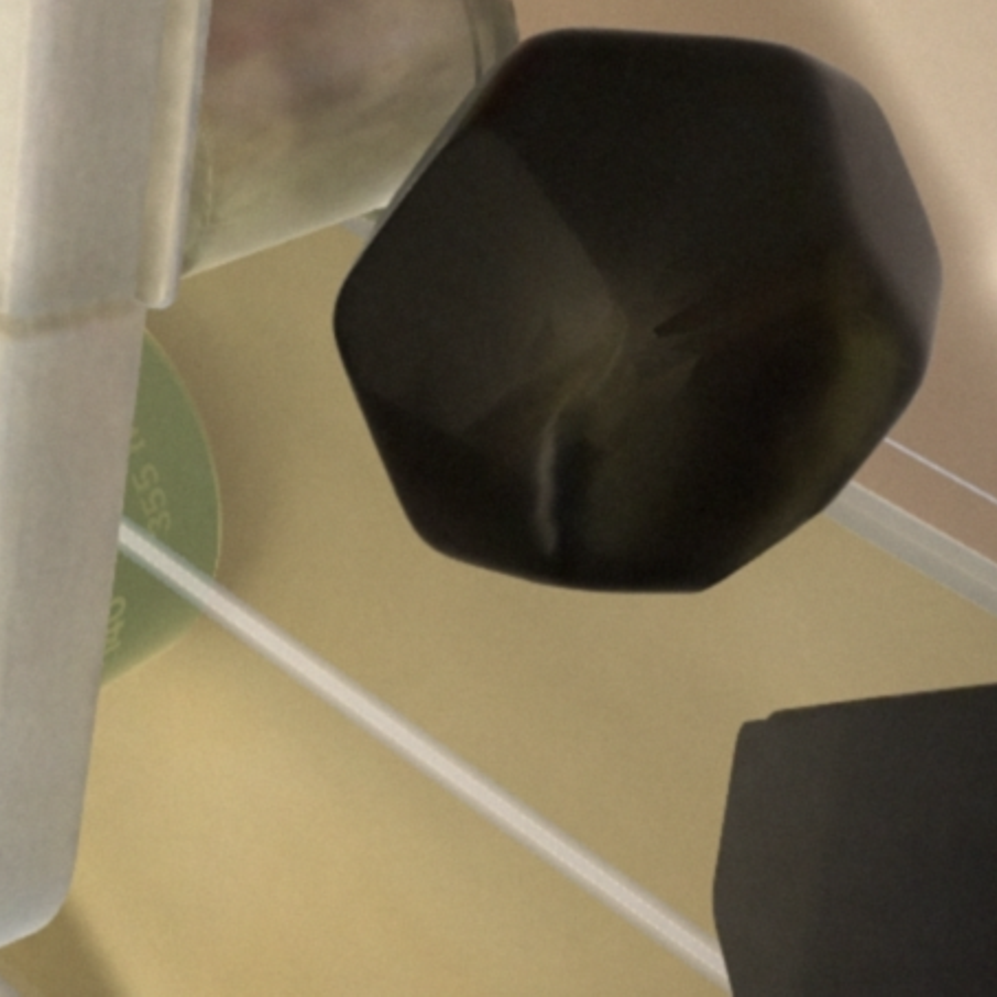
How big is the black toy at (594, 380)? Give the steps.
Actual size ≈ 6.1 cm
Edges: (464, 563), (824, 59)
Size in the image = √((824 − 464)² + (563 − 59)²) = 619 px
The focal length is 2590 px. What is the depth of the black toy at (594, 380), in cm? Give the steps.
Distance = focal length × actual size ÷ size in the image = 2590 × 6.1 ÷ 619 = 25.5 cm
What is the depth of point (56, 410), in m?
0.182
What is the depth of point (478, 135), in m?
0.255
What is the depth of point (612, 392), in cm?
24.1
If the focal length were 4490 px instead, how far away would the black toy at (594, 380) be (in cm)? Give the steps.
Distance = focal length × actual size ÷ size in the image = 4490 × 6.1 ÷ 619 = 44.2 cm
